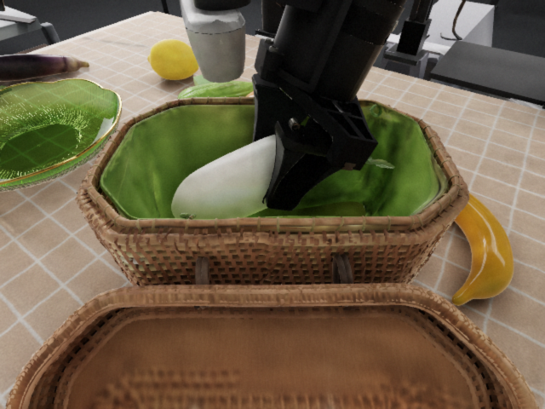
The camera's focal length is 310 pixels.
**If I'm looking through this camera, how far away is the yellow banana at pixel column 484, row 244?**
approximately 0.282 m

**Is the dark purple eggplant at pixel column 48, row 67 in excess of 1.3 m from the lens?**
no

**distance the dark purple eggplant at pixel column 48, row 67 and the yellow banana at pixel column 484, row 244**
approximately 0.727 m

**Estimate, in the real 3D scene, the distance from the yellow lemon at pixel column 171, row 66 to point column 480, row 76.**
approximately 0.558 m

